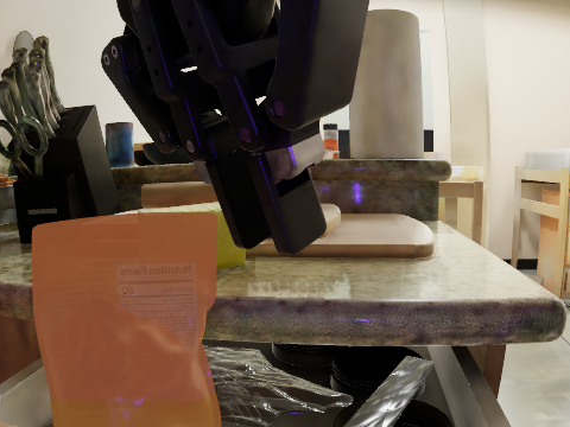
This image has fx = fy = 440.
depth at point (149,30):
5.5 inches
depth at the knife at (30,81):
20.7 inches
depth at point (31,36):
47.6 inches
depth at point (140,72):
7.1 inches
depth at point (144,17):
5.4 inches
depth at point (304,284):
14.9 inches
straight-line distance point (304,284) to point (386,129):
18.4 inches
